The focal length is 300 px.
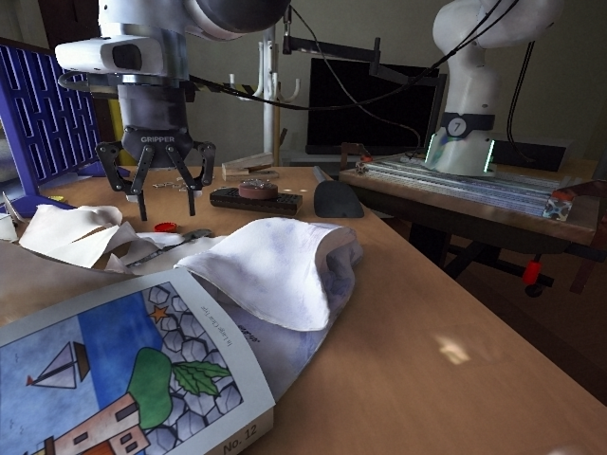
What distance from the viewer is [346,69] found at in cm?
202.5

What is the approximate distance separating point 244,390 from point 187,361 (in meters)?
0.04

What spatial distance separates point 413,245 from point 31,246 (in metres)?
0.80

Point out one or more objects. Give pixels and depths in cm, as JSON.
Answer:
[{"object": "black remote", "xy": [221, 195], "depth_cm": 52.2}, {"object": "stapler", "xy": [261, 160], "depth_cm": 73.0}, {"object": "white sheet", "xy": [80, 253], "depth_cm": 30.7}, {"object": "coat stand", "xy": [266, 69], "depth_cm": 101.6}, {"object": "spatula", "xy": [340, 193], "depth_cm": 57.3}]

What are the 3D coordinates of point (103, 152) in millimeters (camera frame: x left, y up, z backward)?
(239, 90, -358)

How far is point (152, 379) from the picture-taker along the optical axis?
0.18 m

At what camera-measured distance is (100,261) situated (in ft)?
1.16

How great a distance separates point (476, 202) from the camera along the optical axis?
701 millimetres

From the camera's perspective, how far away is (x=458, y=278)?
177.9 cm

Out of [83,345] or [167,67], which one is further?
[167,67]

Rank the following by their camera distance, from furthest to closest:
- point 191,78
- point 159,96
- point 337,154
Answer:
point 337,154
point 191,78
point 159,96

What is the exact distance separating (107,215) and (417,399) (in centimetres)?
44.7

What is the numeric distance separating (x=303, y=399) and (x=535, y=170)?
4.245 feet

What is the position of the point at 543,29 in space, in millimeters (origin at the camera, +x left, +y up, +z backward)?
(-468, 385, -583)

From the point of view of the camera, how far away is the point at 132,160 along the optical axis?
1339mm

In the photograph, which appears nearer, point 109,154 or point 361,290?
point 361,290

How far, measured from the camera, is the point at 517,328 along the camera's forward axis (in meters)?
1.39

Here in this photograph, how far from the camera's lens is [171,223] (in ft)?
1.48
